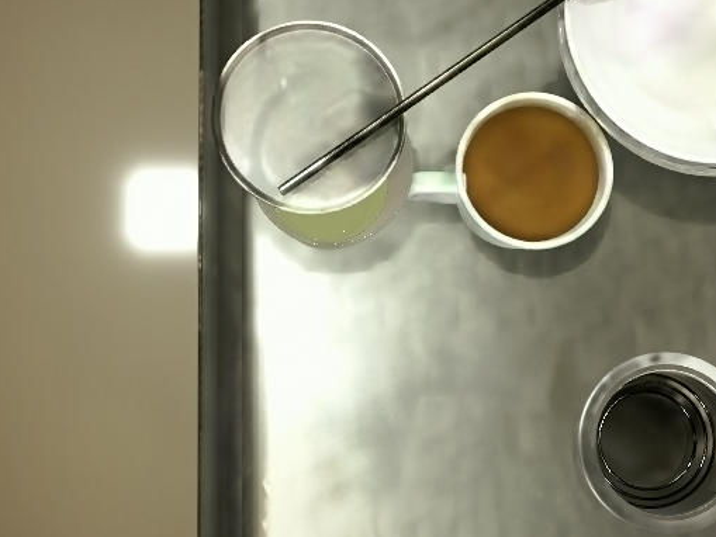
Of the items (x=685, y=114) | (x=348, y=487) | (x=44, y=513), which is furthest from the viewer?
(x=348, y=487)

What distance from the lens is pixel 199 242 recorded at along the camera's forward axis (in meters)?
0.530

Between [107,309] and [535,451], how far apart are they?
0.302 metres

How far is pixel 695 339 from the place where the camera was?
0.726 metres

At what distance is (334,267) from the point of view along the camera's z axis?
718mm

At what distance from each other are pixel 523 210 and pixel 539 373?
4.24 inches

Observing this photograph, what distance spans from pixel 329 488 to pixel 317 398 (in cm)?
5.4

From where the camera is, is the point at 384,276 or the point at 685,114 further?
the point at 384,276

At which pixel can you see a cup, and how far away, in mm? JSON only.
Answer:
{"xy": [522, 194], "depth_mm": 674}

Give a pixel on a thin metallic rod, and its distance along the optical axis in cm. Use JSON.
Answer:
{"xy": [488, 48], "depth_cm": 60.6}

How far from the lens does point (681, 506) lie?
0.738 meters

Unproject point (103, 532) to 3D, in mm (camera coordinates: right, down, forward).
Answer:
(-111, 115, 514)

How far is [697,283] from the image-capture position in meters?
0.729

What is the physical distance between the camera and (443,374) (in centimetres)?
71.5

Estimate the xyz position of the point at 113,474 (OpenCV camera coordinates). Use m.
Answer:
(-0.107, 0.090, 0.517)

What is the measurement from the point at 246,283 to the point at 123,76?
20.6 cm

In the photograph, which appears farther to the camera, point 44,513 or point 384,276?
point 384,276

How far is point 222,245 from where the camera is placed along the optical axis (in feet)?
2.330

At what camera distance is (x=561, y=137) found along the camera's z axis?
0.679 metres
